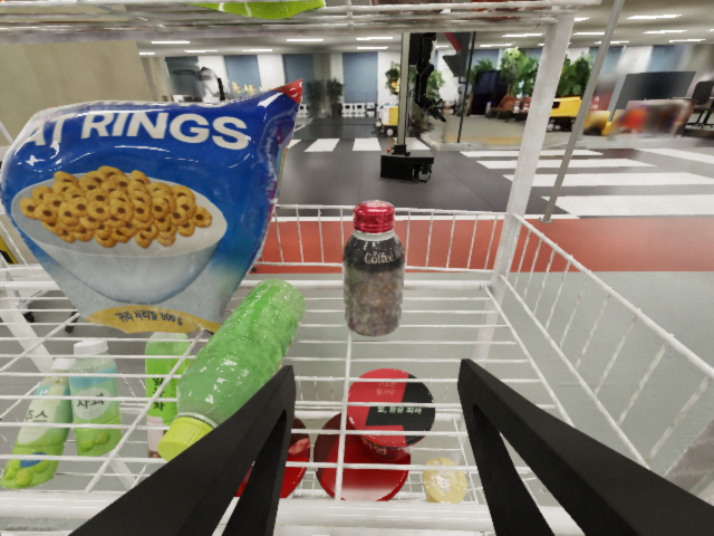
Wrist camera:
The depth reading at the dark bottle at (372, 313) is 0.287 m.
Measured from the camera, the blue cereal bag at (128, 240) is 0.276 m away.
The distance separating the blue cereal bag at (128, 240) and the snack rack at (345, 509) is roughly 0.280 m.
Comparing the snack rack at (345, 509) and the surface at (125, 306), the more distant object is the surface at (125, 306).
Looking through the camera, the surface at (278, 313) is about 0.260 m away.
